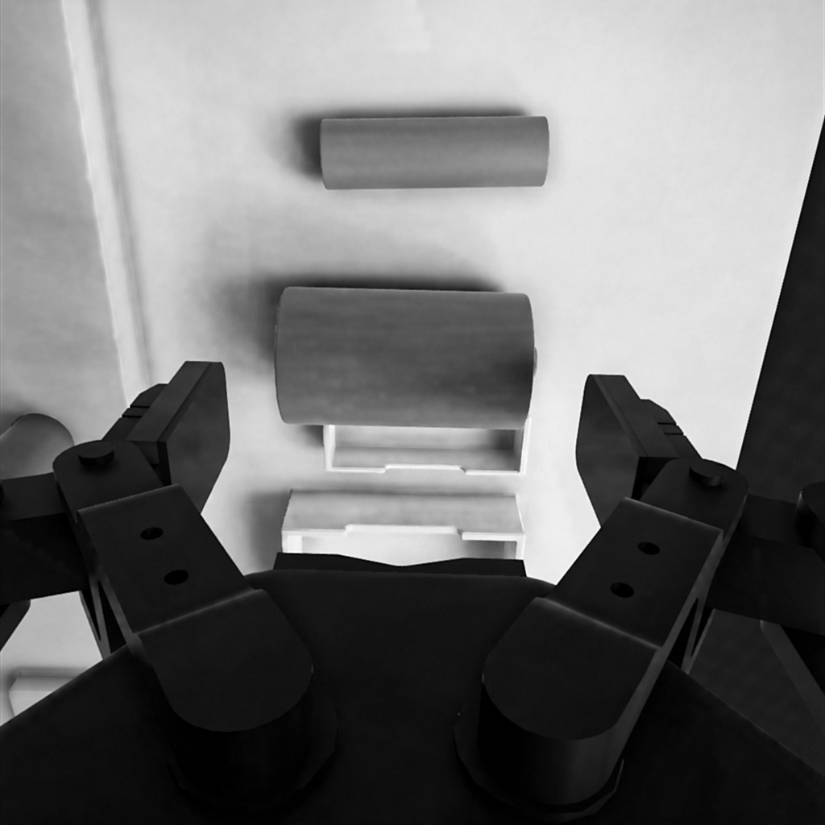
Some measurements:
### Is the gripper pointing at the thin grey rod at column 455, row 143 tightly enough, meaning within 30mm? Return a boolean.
false

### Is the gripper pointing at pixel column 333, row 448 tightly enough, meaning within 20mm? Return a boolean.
false

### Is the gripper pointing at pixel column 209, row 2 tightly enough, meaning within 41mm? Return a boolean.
false

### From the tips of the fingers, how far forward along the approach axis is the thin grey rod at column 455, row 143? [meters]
approx. 0.027m

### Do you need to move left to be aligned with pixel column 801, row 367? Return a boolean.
false

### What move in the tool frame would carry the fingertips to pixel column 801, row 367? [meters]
0.110m right / 0.011m down / 0.049m forward

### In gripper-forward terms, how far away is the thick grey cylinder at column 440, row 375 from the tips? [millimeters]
approx. 9mm

